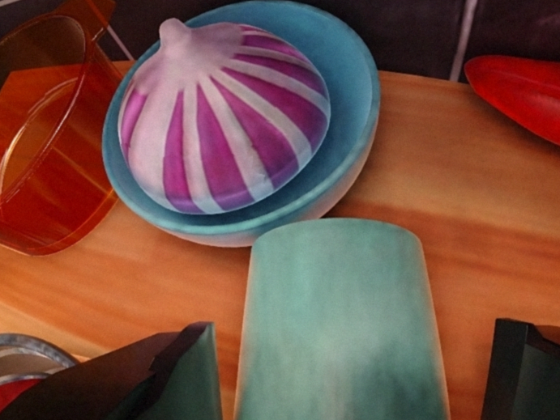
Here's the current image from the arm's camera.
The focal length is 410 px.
A string stretched from the orange clear pot at (31, 93) to point (296, 52) would measure 0.127 meters.
How much farther the orange clear pot at (31, 93) is than point (263, 188) from the camera: 0.058 meters.
Measured point to point, point (263, 188) and point (259, 312) are 0.032 meters apart.
From the viewpoint of this photo, point (296, 52) is 0.095 meters away.
Judging by eye, point (105, 293) is 0.121 meters from the camera.
The range from the camera to point (415, 379) is 0.060 meters.
The camera is separated from point (259, 312) by 0.072 meters.
